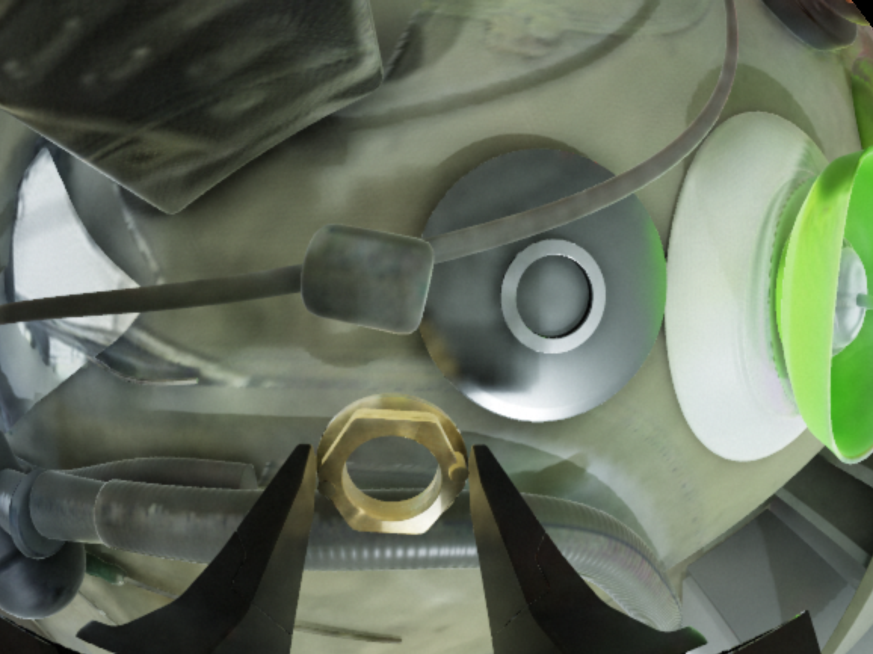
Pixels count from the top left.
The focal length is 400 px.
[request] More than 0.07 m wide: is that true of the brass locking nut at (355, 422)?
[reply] No.
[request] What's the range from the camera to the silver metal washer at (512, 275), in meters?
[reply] 0.143
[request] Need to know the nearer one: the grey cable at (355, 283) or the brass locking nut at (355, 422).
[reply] grey cable
